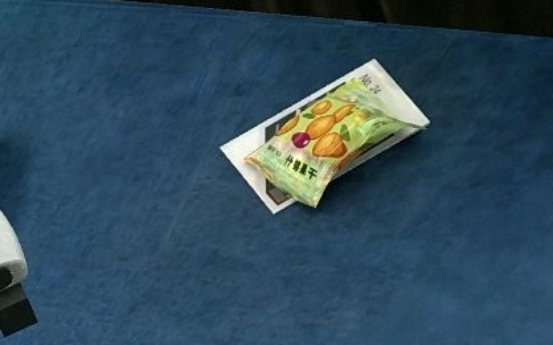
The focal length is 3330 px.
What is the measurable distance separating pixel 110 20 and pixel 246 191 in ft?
0.801

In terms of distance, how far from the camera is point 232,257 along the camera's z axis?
8.068 feet

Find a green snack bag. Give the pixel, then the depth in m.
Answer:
[290, 163], 2.488 m

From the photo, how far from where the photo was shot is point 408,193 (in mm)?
2460

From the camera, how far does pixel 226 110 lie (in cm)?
256.8

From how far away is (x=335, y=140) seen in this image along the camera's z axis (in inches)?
97.22

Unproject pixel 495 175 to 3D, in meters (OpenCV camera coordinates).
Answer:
(0.161, 0.002, 2.451)

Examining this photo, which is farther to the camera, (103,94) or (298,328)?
(103,94)

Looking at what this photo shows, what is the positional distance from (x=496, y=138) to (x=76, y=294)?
0.333 metres

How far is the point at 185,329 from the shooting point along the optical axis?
2420 millimetres

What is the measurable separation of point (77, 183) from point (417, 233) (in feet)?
0.937

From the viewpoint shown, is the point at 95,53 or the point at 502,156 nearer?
the point at 502,156

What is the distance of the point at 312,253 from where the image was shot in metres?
2.442

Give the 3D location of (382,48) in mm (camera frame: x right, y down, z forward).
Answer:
(82, -96, 2573)

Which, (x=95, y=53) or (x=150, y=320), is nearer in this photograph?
(x=150, y=320)

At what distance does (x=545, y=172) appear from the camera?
2.441 m

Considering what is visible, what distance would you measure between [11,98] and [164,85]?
0.127 meters

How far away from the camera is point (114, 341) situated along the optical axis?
2.429 metres
